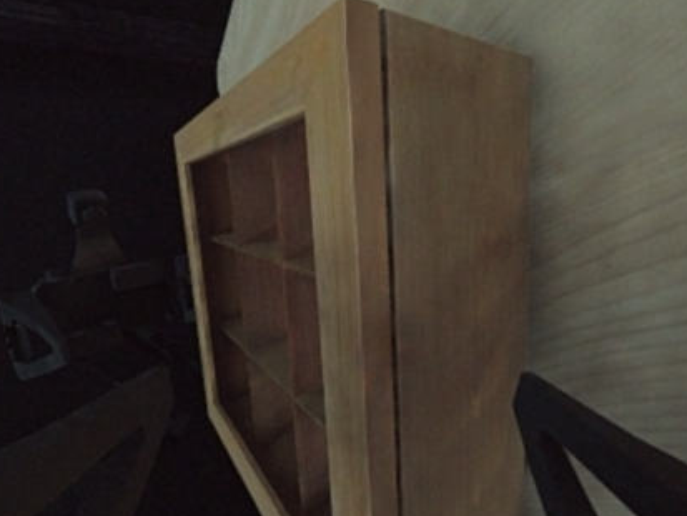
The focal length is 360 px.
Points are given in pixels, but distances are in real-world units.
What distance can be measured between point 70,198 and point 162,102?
3.508ft

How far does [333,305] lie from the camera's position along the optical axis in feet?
0.361

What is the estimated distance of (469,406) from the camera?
0.133 m

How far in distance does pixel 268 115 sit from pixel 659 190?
0.130 m

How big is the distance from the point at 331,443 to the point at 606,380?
0.101 meters

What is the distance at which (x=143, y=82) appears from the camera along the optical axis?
1.189 metres

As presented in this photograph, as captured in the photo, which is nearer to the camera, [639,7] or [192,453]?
[639,7]

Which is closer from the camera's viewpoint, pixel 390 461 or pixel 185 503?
pixel 390 461

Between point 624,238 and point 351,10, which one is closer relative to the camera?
point 351,10

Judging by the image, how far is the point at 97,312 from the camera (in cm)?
35.0

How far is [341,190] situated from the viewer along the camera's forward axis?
9.7 cm

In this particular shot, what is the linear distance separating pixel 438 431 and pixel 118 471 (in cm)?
9.3

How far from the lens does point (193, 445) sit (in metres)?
1.019

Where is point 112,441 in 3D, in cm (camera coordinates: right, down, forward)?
(-5.0, 4.0, 8.4)

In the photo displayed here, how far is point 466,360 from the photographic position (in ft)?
0.422

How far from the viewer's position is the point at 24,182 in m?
0.974

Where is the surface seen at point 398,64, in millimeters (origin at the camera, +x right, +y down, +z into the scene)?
(15, -53, 96)

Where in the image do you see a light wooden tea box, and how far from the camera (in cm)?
[341, 292], 10.5 cm
